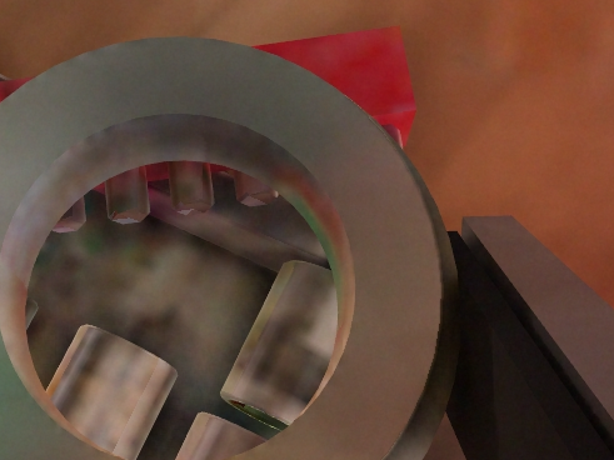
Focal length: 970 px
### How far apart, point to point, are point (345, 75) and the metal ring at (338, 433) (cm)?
8

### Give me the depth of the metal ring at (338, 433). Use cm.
6

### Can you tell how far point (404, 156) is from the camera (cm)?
7

